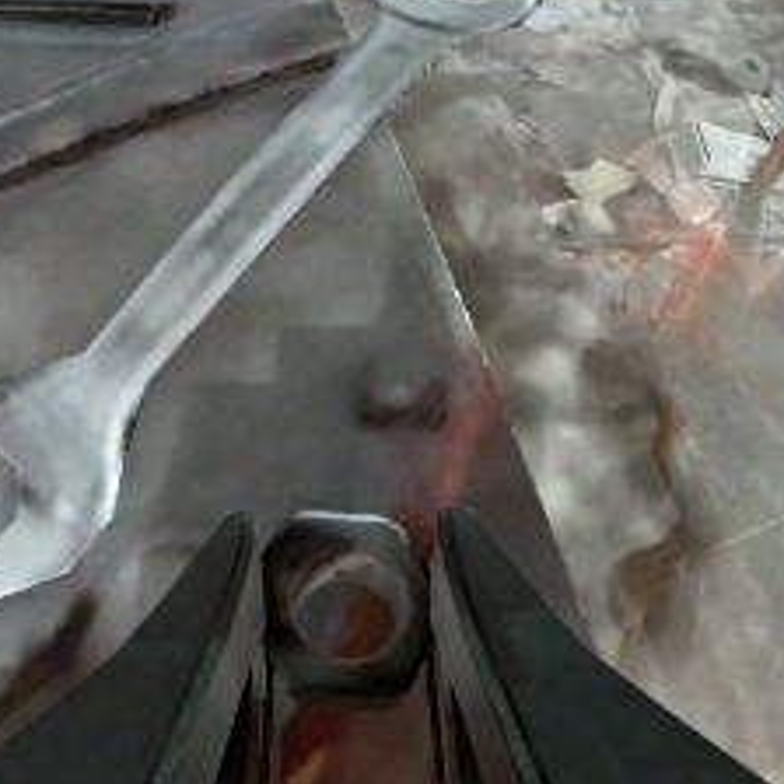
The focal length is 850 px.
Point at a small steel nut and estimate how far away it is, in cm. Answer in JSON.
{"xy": [390, 554], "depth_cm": 9.0}
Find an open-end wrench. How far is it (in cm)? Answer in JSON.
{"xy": [54, 446], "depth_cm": 13.4}
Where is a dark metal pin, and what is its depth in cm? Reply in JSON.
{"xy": [36, 12], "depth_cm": 18.9}
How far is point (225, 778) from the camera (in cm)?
7.9
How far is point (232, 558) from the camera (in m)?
0.083
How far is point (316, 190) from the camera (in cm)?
16.6
